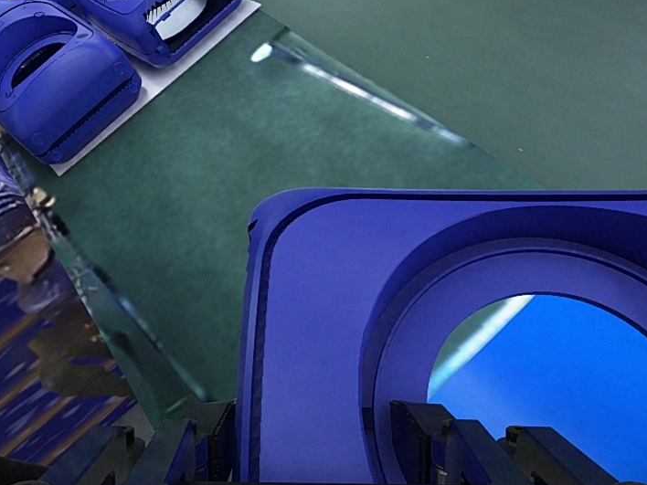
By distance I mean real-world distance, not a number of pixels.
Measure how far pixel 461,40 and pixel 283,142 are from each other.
approx. 23.5 cm
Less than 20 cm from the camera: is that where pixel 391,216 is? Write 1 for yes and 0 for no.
1
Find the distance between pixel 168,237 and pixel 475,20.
approx. 42.6 cm
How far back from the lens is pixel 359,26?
approx. 67.5 cm
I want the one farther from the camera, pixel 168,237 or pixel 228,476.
pixel 168,237
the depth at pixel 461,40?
approx. 61.1 cm
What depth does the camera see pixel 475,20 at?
approx. 62.2 cm
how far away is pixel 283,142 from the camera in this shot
approx. 57.4 cm
